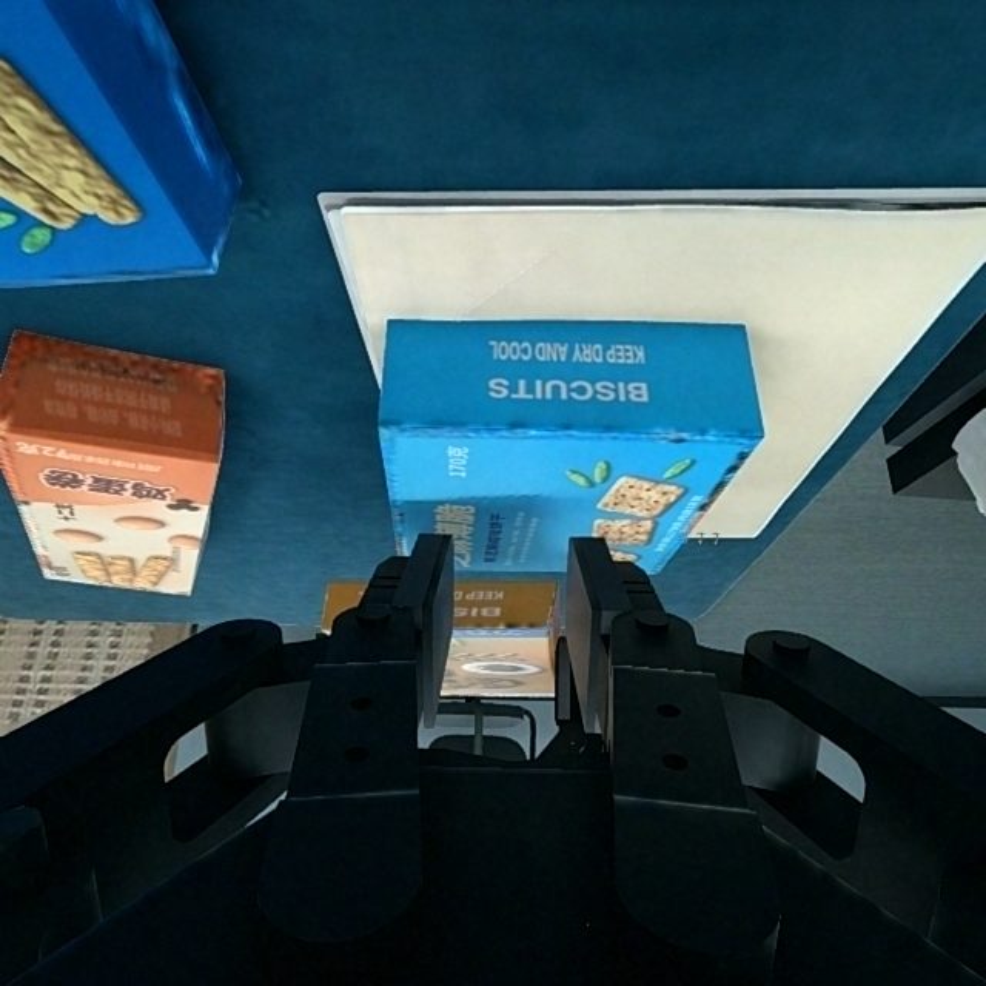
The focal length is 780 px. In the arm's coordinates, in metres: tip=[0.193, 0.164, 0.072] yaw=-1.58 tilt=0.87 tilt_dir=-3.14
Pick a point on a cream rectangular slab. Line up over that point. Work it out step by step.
Cream rectangular slab: at (804, 273)
Where the gripper would land: (514, 92)
Offset right in the picture ≈ 0.101 m
Offset up in the picture ≈ -0.065 m
Picture right, in the arm's axes = (cos(yaw), sin(yaw)) = (cos(-1.58), sin(-1.58)) = (-0.009, -1.000)
Picture up, in the arm's axes = (-sin(yaw), cos(yaw)) = (1.000, -0.009)
Move = offset right * picture right + offset up * picture up = 0.101 * (-0.009, -1.000) + (-0.065) * (1.000, -0.009) = (-0.066, -0.100) m
Target = tip + move = (0.193, 0.164) + (-0.066, -0.100) = (0.127, 0.064) m
Distance to move = sqrt((-0.066)^2 + (-0.100)^2) = 0.120 m
Already lined up (within 0.02 m)? 0.120 >= 0.02, so no
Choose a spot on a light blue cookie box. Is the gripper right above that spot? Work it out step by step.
Light blue cookie box: at (663, 450)
Where the gripper would land: (514, 92)
Offset right in the picture ≈ 0.057 m
Offset up in the picture ≈ -0.106 m
Picture right, in the arm's axes = (cos(yaw), sin(yaw)) = (cos(-1.58), sin(-1.58)) = (-0.009, -1.000)
Picture up, in the arm's axes = (-sin(yaw), cos(yaw)) = (1.000, -0.009)
Move = offset right * picture right + offset up * picture up = 0.057 * (-0.009, -1.000) + (-0.106) * (1.000, -0.009) = (-0.107, -0.056) m
Target = tip + move = (0.193, 0.164) + (-0.107, -0.056) = (0.086, 0.108) m
Distance to move = sqrt((-0.107)^2 + (-0.056)^2) = 0.121 m
Lined up (within 0.02 m)? 0.121 >= 0.02, so no
